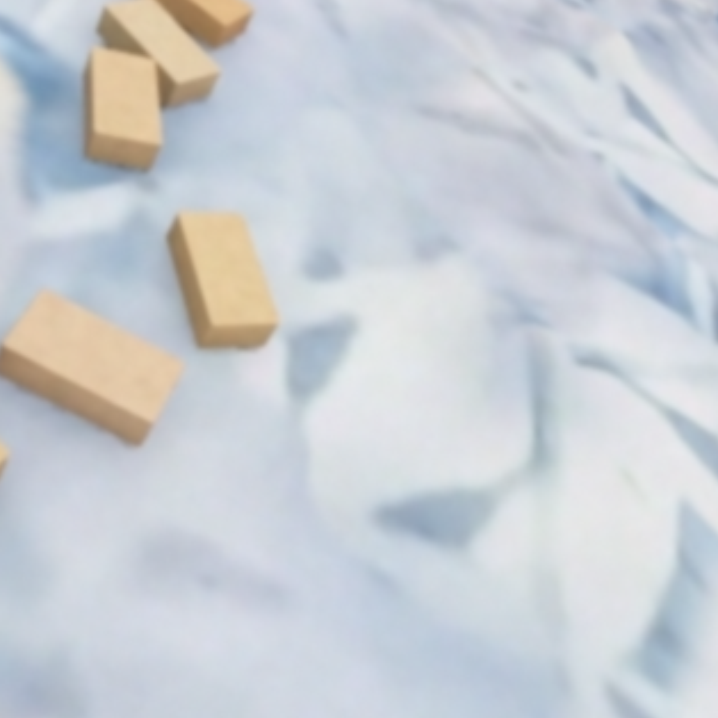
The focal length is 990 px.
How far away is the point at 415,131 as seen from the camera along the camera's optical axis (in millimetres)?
186

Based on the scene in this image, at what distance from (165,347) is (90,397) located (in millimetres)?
17

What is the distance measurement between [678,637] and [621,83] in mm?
142

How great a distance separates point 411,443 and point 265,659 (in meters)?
0.039

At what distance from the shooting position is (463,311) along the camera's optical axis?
0.531 feet

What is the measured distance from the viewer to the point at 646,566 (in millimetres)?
147

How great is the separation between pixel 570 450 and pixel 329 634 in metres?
0.053

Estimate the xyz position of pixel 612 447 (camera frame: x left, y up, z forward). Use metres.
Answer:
(-0.039, -0.013, 0.158)

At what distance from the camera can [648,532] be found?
151 mm

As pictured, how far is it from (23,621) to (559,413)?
0.283 ft

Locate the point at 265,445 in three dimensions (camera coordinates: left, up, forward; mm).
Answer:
(12, -11, 129)

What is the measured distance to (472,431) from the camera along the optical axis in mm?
147

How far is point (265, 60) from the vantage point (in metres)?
0.178

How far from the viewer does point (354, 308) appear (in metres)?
0.151

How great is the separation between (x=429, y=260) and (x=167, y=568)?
73mm

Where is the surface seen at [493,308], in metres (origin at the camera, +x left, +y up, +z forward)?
(-0.022, 0.009, 0.165)

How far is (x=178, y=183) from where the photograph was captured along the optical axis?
150mm

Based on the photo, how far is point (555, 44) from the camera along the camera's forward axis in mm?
234
